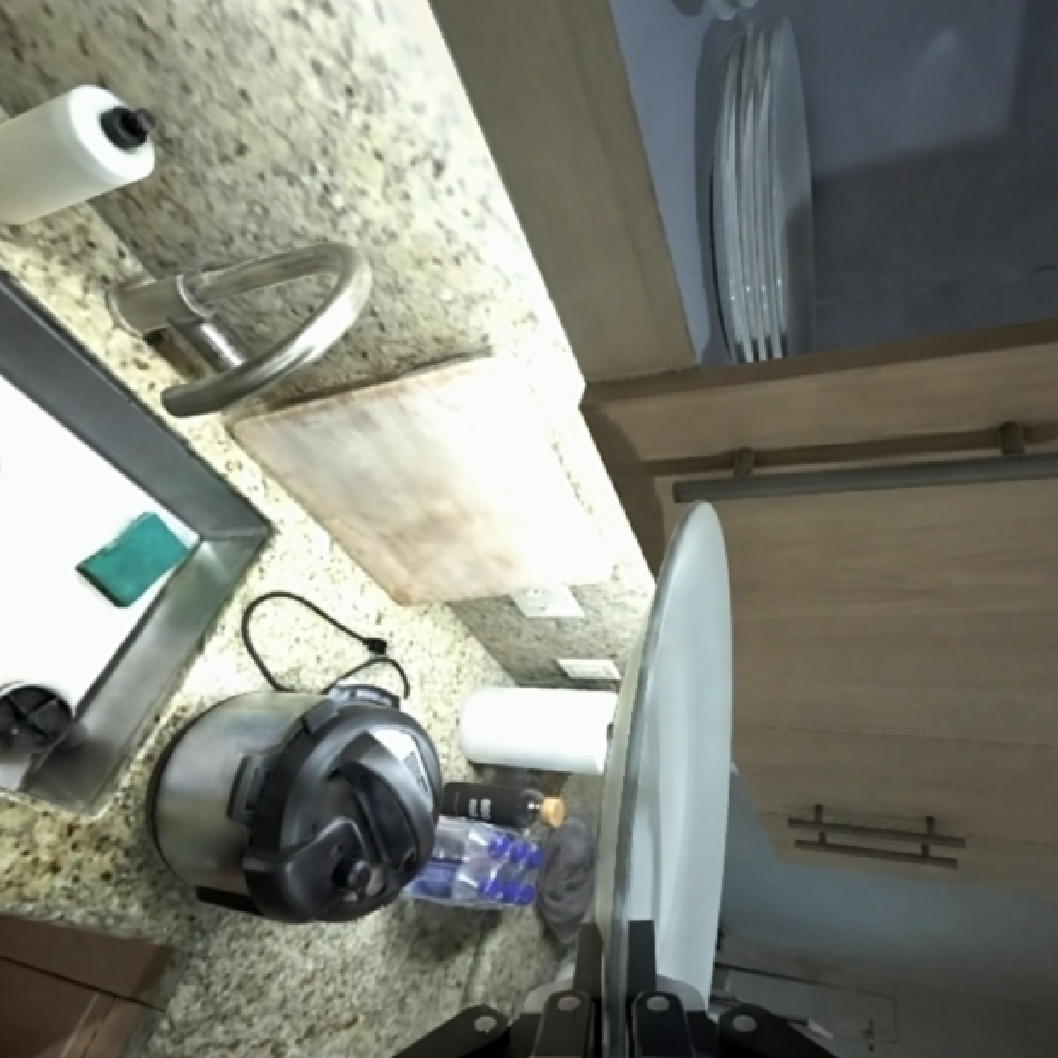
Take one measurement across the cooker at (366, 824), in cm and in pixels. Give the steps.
Actual size ≈ 17.8 cm
Edge pixels: (262, 793), (434, 844)
Size in the image = √((434 − 262)² + (844 − 793)²) = 179 px
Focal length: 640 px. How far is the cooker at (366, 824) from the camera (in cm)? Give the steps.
Distance = focal length × actual size / size in the image = 640 × 17.8 / 179 = 63.6 cm
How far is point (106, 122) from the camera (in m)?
0.493
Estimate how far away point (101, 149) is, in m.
0.498
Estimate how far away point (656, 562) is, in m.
0.459
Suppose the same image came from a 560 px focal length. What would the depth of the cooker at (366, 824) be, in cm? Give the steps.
Distance = focal length × actual size / size in the image = 560 × 17.8 / 179 = 55.7 cm
